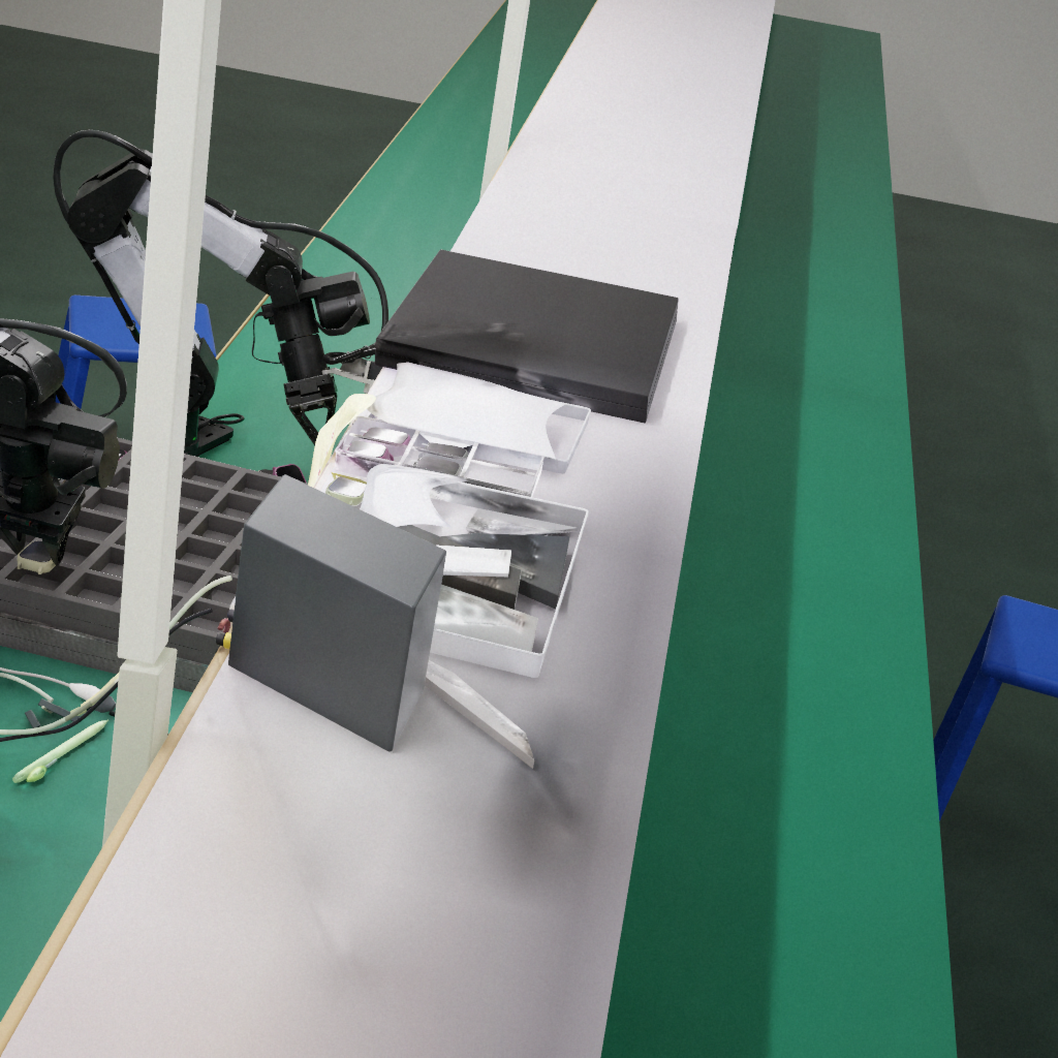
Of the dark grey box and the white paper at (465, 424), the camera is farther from the white paper.
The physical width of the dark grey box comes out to 0.2m.
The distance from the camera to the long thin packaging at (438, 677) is 1.9m.
